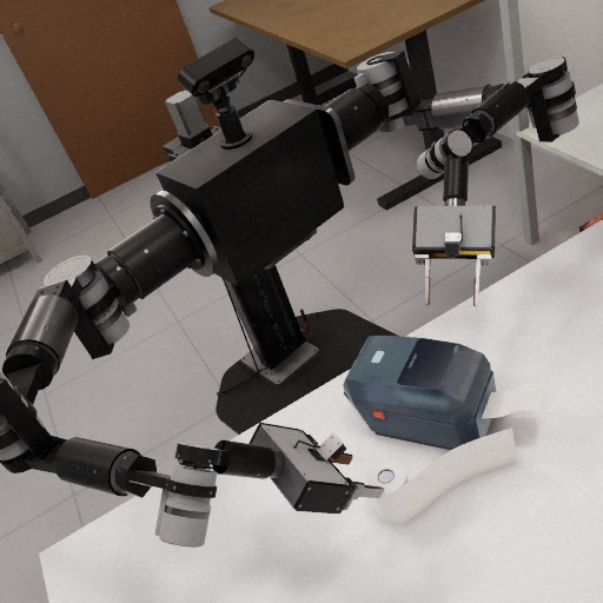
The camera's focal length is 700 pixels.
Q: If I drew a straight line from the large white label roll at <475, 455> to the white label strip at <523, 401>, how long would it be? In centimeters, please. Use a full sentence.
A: The distance of the large white label roll at <475, 455> from the white label strip at <523, 401> is about 11.4 cm.
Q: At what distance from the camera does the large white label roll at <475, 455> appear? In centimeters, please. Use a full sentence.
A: From the viewpoint of this photo, the large white label roll at <475, 455> is 110.5 cm away.
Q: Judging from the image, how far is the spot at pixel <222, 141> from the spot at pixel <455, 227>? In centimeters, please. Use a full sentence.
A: The distance of the spot at pixel <222, 141> from the spot at pixel <455, 227> is about 54.2 cm.
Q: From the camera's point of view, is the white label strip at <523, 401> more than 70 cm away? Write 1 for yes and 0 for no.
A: 1
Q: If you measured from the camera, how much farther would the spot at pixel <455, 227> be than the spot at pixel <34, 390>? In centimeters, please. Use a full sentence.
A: Behind the spot at pixel <34, 390>, at a greater camera distance, sits the spot at pixel <455, 227>, by 17.2 cm.
